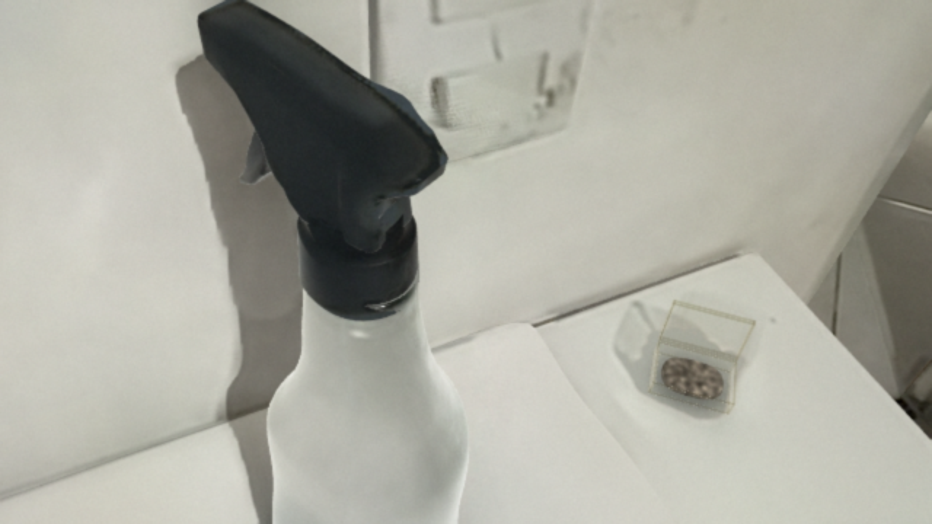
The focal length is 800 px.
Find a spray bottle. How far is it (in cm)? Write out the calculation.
Pixel: (337, 449)
Endpoints: (273, 397), (459, 397)
Size in the image = 459 − 273 = 186 px
True size ≈ 6.4 cm
Depth = focal length × true size / size in the image = 800 × 6.4 / 186 = 27.5 cm
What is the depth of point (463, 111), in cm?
30.3
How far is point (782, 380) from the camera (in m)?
0.43
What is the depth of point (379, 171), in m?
0.17
